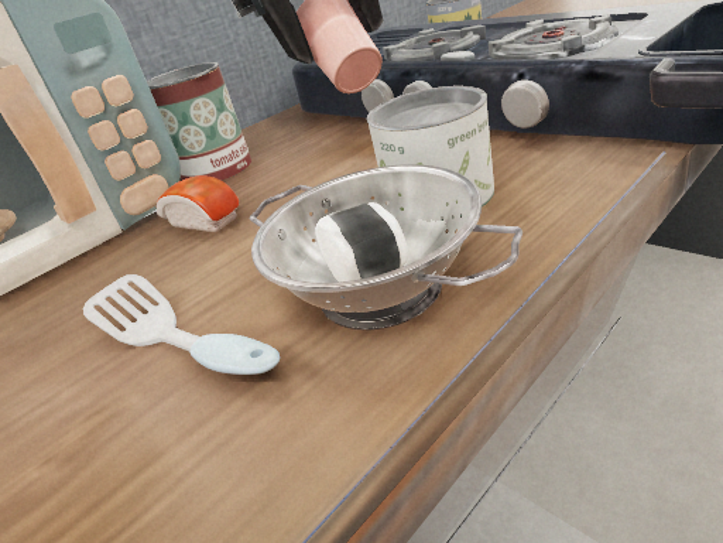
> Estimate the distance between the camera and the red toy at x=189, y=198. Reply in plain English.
From the look of it, the red toy at x=189, y=198 is 12.8 inches from the camera.
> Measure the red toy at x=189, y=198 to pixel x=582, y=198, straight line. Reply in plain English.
The red toy at x=189, y=198 and pixel x=582, y=198 are 9.0 inches apart.
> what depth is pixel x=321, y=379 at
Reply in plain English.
Pixel x=321, y=379 has a depth from the camera of 7.9 inches.
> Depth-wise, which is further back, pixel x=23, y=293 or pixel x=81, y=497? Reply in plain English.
From the camera's viewpoint, the farther of pixel x=23, y=293 and pixel x=81, y=497 is pixel x=23, y=293.
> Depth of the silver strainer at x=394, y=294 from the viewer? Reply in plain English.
From the look of it, the silver strainer at x=394, y=294 is 7.6 inches from the camera.
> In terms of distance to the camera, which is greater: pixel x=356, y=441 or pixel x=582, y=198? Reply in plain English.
Between pixel x=356, y=441 and pixel x=582, y=198, the object deeper in the scene is pixel x=582, y=198.
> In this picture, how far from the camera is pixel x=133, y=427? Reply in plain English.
Relative to the camera, pixel x=133, y=427 sits at a depth of 8.0 inches.
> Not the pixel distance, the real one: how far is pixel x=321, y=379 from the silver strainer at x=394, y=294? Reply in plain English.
The distance from pixel x=321, y=379 to the silver strainer at x=394, y=294 is 1.7 inches.
